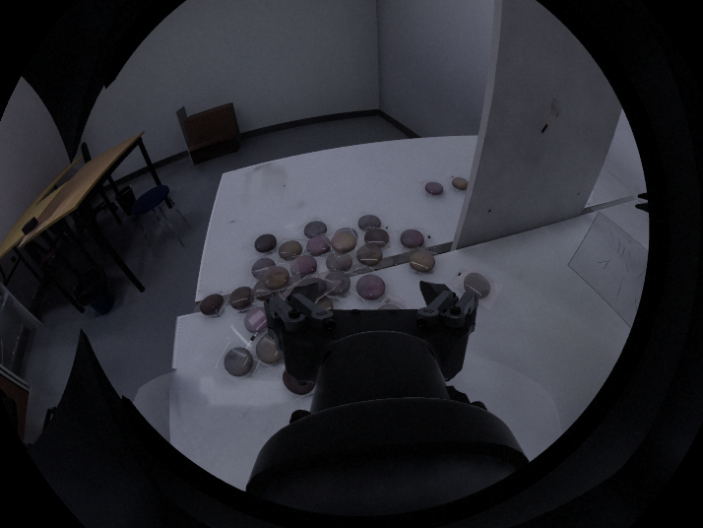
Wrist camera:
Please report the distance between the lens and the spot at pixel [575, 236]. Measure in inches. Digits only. 19.0
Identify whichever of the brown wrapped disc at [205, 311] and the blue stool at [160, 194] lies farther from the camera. blue stool
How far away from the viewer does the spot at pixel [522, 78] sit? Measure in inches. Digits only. 9.5
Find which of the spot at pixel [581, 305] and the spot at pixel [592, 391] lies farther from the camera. spot at pixel [581, 305]
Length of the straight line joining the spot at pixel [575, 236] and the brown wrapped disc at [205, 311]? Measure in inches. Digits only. 31.9
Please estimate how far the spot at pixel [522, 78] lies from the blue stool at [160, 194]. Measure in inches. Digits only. 73.7
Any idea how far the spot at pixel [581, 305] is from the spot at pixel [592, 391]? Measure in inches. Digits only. 6.7
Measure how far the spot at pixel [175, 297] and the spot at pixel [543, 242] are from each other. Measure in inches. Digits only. 66.8
